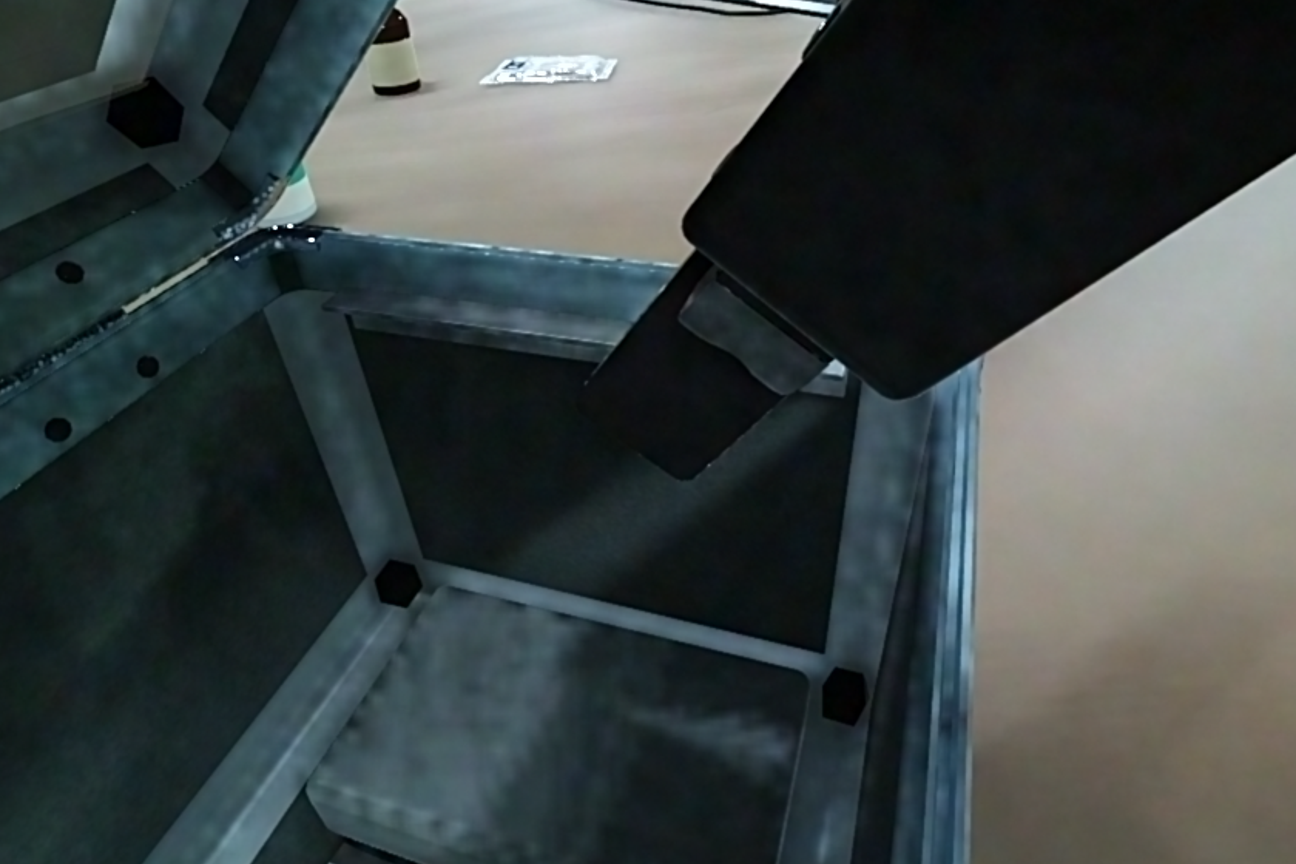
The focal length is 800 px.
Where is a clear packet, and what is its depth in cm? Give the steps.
Pixel: (525, 71)
Edges: (496, 70), (612, 66)
Apparent span = sqrt((612 - 496)**2 + (70 - 66)**2) = 116 px
True span ~ 11.4 cm
Distance = focal length * true span / apparent span = 800 * 11.4 / 116 = 78.6 cm
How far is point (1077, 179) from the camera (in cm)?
5.4
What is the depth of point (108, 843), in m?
0.17
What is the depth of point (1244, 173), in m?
0.05
